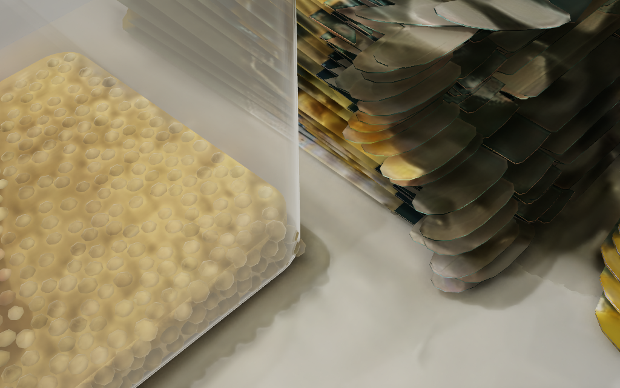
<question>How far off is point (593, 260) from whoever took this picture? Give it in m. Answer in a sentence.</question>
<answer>The distance from the camera to point (593, 260) comes out to 0.252 m.</answer>
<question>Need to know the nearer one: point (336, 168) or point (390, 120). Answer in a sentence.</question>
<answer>In the comparison between point (336, 168) and point (390, 120), the closer to the camera is point (390, 120).</answer>
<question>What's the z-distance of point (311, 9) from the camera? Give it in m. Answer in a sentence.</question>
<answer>The depth of point (311, 9) is 0.236 m.</answer>
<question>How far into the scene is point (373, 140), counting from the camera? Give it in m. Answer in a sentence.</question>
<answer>From where the picture was taken, point (373, 140) is about 0.221 m away.</answer>
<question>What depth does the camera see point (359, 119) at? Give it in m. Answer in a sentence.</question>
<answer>In this image, the depth of point (359, 119) is roughly 0.217 m.</answer>
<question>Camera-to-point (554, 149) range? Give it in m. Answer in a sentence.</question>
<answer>The z-distance from the camera to point (554, 149) is 0.248 m.</answer>
